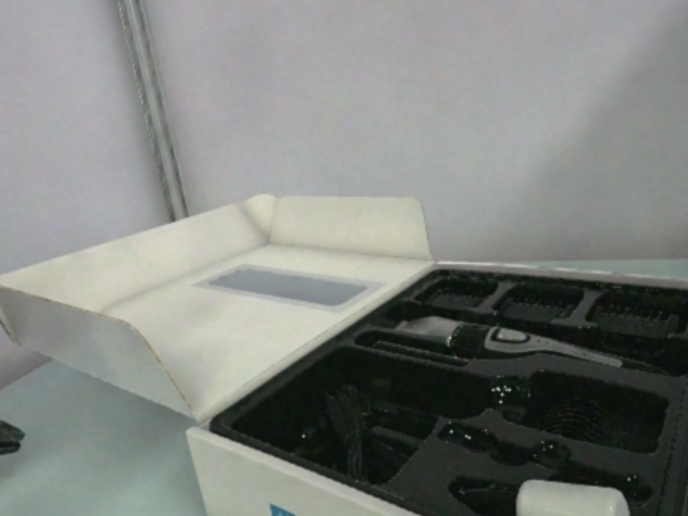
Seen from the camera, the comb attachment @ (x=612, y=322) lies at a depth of 32.0 centimeters.
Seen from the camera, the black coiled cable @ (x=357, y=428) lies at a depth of 26.9 centimeters.
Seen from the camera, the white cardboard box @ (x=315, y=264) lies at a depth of 47.7 centimeters.
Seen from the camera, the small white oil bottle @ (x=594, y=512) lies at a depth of 15.4 centimeters.
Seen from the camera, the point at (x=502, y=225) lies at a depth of 63.3 centimeters.
